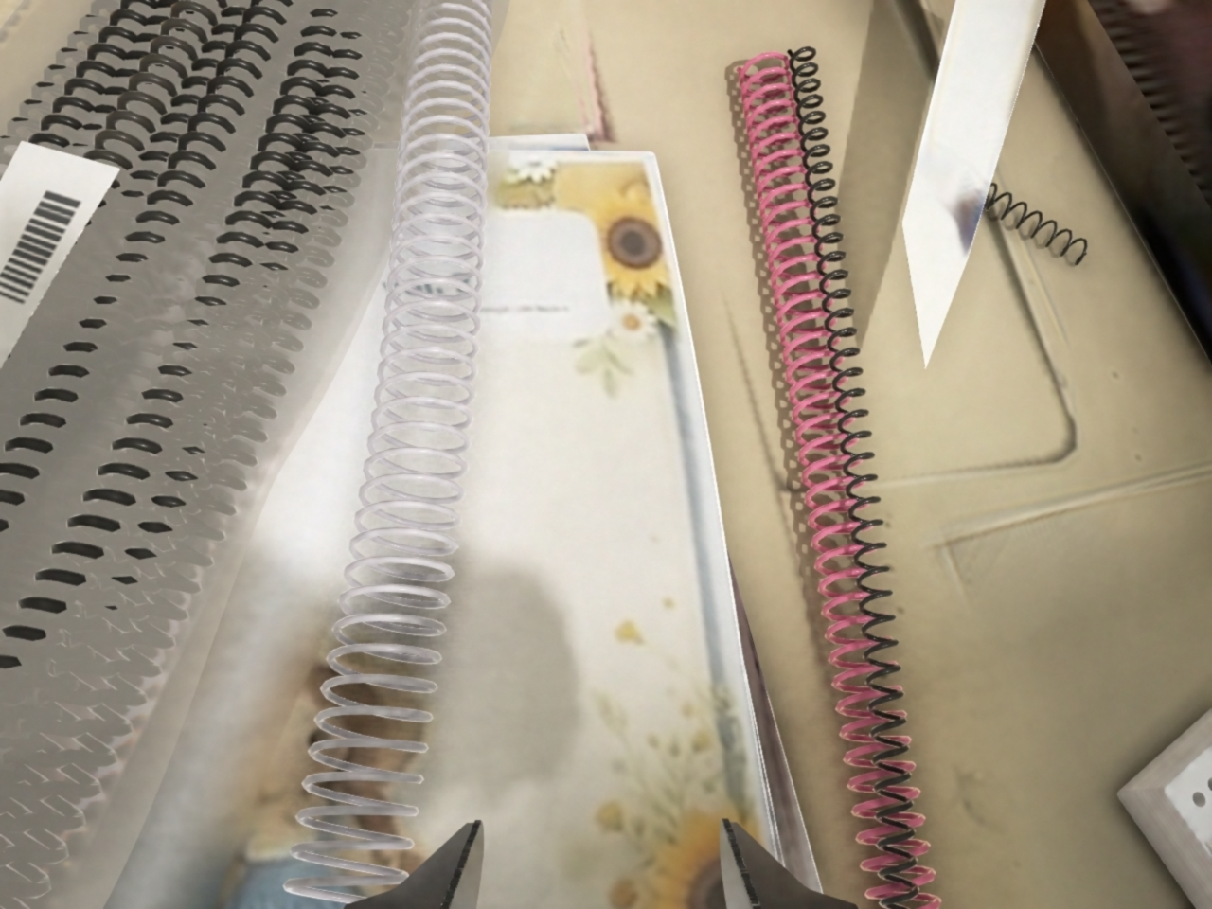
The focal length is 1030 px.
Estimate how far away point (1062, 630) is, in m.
0.280
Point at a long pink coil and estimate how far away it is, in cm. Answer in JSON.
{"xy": [793, 187], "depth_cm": 29.7}
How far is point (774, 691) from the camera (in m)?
0.259
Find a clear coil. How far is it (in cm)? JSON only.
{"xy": [370, 836], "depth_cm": 20.6}
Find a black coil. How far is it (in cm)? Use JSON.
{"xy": [998, 198], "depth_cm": 32.6}
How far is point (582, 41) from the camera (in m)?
0.325
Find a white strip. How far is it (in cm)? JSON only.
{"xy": [967, 81], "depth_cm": 29.5}
